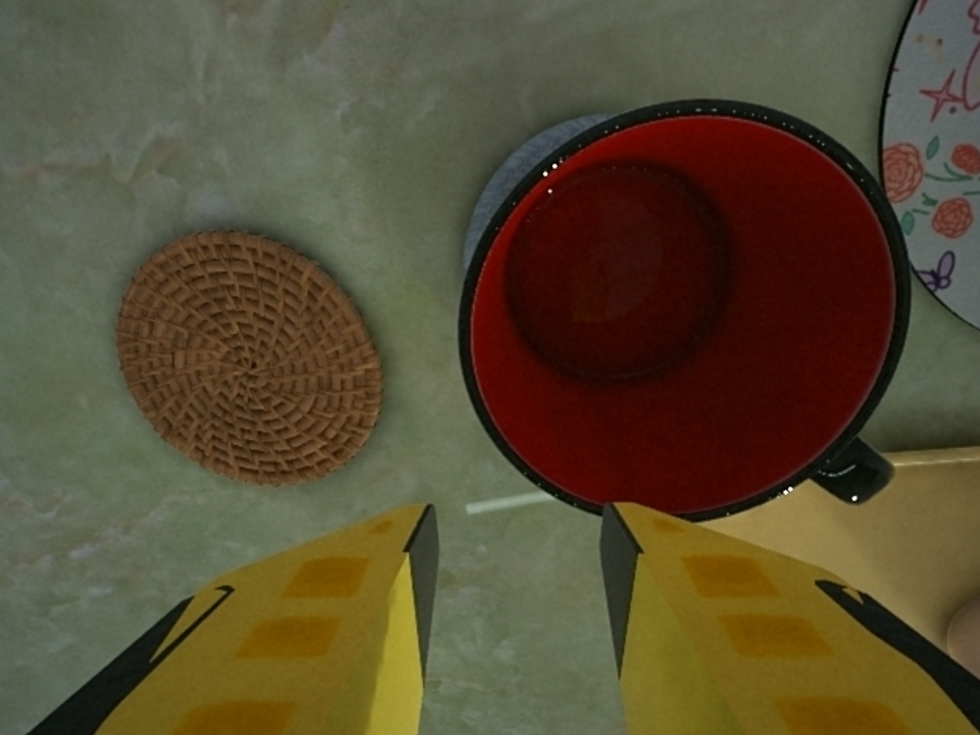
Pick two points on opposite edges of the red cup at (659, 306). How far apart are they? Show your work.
Physical size ≈ 8.7 cm
Edge pixels: (460, 294), (909, 323)
Size in pixels = sqrt((909 - 460)^2 + (323 - 294)^2) = 450 px
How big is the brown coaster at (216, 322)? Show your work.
Physical size ≈ 10.7 cm
Edge pixels: (148, 258), (350, 460)
Size in pixels = sqrt((350 - 148)^2 + (460 - 258)^2) = 286 px
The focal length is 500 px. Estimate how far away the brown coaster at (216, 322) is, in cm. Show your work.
Depth = focal length * physical size / size in pixels = 500 * 10.7 / 286 = 18.7 cm
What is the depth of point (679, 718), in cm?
5.6
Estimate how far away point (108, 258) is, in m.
0.19
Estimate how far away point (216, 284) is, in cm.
18.6
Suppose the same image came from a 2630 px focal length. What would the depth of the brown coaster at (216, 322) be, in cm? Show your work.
Depth = focal length * physical size / size in pixels = 2630 * 10.7 / 286 = 98.4 cm
